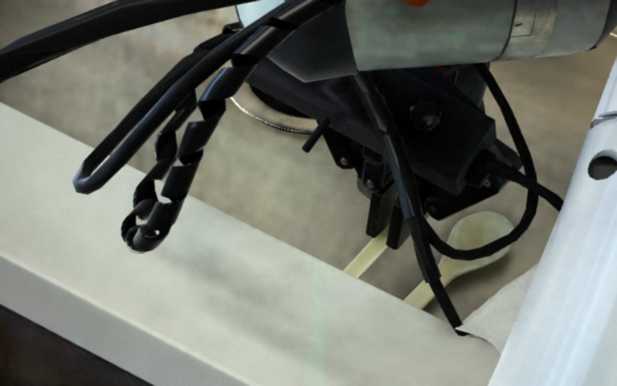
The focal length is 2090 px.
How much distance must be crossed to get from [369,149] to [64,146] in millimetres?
179

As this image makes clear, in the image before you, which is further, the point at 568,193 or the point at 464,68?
the point at 464,68

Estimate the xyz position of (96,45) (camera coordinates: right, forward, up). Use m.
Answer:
(-0.139, 1.367, 0.096)

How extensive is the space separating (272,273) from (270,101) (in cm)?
39.0

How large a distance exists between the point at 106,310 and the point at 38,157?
0.347 feet

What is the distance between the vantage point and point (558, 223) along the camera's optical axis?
0.466 metres

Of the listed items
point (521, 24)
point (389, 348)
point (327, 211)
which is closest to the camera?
point (521, 24)

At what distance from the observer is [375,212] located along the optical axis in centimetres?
118.9

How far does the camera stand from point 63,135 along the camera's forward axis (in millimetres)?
1074

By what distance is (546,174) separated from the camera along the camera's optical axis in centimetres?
131.4

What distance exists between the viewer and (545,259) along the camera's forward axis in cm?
46.4

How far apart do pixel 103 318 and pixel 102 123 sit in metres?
0.334

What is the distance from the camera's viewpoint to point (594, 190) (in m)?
0.448

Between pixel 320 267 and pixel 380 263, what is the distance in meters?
0.233

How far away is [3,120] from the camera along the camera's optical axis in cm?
107.8

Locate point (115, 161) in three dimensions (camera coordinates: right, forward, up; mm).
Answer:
(-82, 891, 14)

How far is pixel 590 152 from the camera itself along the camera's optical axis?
46.0cm

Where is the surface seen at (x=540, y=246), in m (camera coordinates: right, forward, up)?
(0.141, 1.272, -0.032)

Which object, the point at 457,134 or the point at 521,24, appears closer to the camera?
the point at 521,24

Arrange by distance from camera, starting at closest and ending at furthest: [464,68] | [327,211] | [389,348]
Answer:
[389,348], [464,68], [327,211]

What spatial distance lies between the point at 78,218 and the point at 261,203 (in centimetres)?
26.1

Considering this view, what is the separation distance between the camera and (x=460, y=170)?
3.281ft

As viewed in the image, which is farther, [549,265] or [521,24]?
[521,24]
